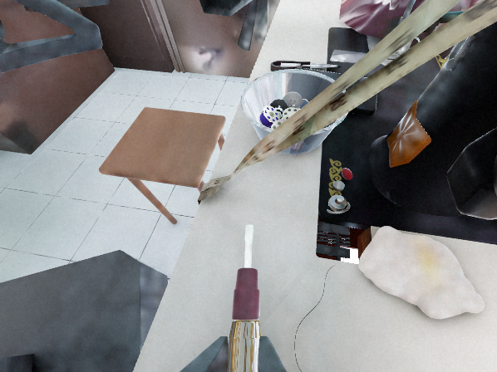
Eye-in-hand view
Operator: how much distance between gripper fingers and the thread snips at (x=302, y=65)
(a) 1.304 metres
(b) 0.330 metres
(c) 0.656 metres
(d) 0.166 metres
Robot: b
